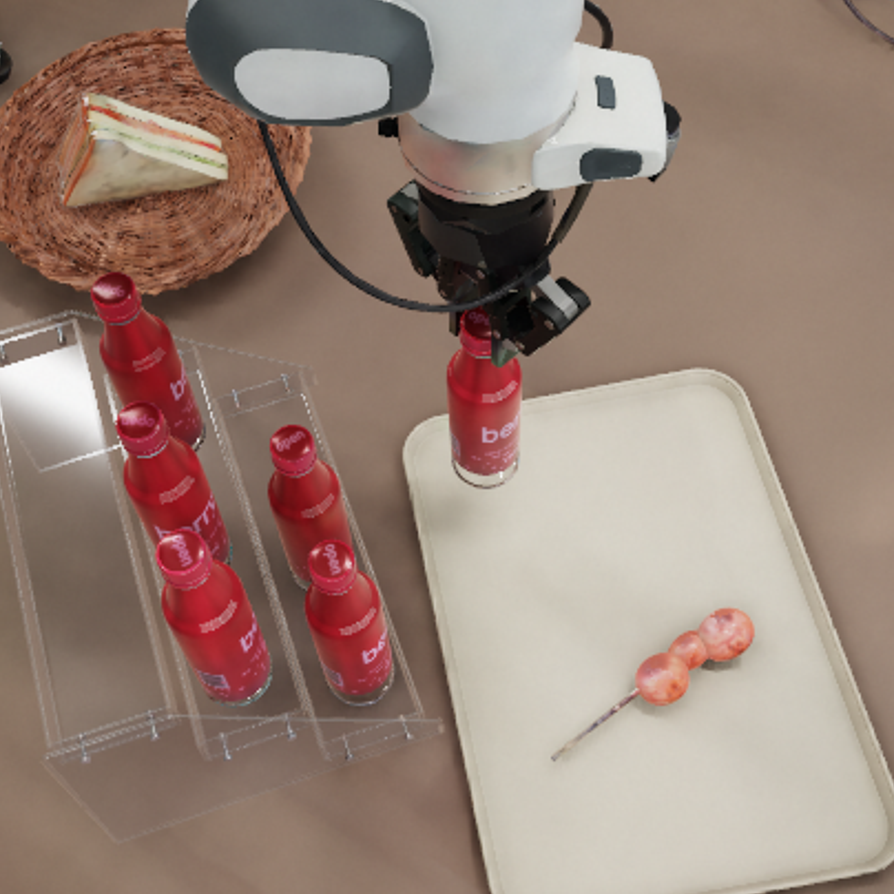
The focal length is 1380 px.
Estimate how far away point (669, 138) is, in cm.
71.8
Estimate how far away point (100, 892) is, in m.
0.913
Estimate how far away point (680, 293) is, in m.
1.133
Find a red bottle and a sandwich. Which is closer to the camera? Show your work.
Red bottle: pixel (220, 649), depth: about 81.1 cm
Sandwich: pixel (129, 144), depth: about 114.9 cm
Compare the depths: 81.1 < 114.9
Closer: red bottle
